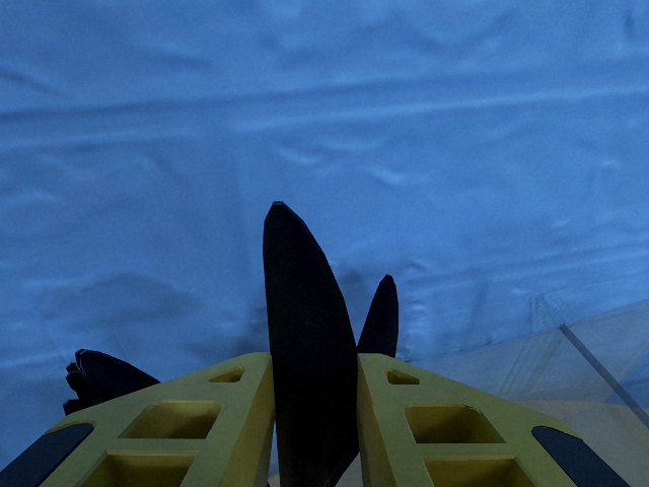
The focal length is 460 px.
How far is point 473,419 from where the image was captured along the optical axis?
0.218ft

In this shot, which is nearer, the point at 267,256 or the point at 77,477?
the point at 77,477

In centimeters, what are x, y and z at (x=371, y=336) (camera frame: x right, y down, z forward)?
(1.5, 3.0, 14.7)

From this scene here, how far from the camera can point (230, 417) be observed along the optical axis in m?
0.063

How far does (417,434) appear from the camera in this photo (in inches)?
2.76

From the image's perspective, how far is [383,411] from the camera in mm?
65

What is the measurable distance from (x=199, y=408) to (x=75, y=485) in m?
0.021

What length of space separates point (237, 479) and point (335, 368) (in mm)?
31

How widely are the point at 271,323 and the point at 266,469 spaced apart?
27 millimetres

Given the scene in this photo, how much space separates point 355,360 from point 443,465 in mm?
32

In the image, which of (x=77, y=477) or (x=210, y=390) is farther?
(x=210, y=390)

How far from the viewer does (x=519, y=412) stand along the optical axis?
64mm

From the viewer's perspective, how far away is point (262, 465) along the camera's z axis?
3.10 inches

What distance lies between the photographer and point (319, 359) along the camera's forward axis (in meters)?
0.085

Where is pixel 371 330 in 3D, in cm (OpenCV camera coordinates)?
(1.5, 2.8, 14.6)

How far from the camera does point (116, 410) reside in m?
0.065

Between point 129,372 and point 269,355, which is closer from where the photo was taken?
point 269,355
